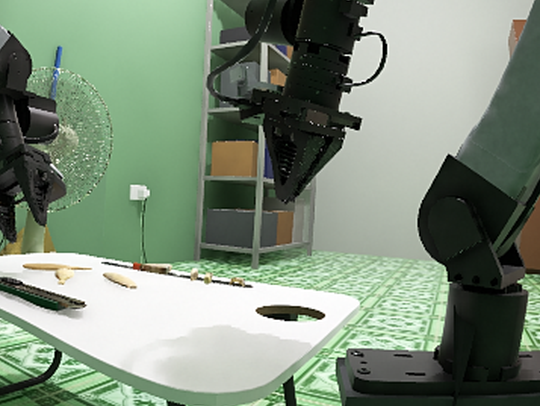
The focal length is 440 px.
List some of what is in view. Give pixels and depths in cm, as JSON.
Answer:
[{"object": "white fan", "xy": [70, 144], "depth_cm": 111.5}]

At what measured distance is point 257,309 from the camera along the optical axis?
0.501m

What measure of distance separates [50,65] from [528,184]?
1.829 metres

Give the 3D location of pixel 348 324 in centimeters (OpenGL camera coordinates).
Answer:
(26.5, -39.1, -140.4)

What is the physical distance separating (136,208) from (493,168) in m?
2.107

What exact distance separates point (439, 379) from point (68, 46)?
1.923 m

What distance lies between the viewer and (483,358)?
0.882 ft

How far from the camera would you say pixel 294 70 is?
0.406m

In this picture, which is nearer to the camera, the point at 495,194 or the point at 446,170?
the point at 495,194

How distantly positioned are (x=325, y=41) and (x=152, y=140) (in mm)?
2033

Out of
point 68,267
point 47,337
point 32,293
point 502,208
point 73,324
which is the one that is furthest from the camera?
point 68,267

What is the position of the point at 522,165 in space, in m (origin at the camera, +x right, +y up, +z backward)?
(0.167, 0.024, -0.260)

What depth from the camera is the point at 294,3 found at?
16.40 inches

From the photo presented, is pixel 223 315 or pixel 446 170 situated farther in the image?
pixel 223 315

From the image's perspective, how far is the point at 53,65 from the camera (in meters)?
1.649

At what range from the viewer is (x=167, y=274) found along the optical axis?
66.7cm

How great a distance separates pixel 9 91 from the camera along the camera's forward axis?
1.722ft

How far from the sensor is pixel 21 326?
0.350m
